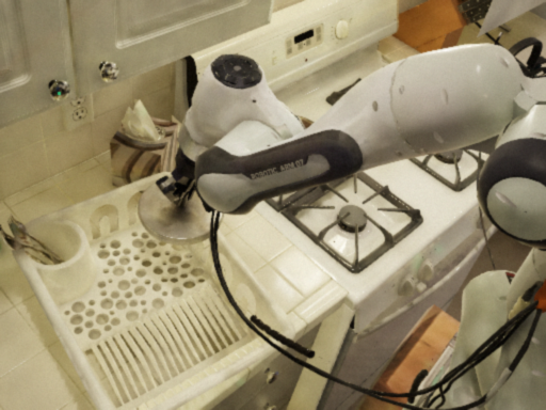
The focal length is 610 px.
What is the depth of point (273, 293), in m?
1.227
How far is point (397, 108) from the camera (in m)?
0.630
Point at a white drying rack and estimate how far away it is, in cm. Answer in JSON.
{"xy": [64, 233], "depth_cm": 114.3}
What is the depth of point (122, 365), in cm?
105.5
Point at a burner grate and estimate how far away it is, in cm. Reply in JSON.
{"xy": [344, 263], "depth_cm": 130.2}
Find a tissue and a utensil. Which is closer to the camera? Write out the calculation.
Tissue: pixel (139, 128), depth ≈ 125.4 cm
Utensil: pixel (25, 230), depth ≈ 109.1 cm
Depths: 109.1 < 125.4
Answer: utensil
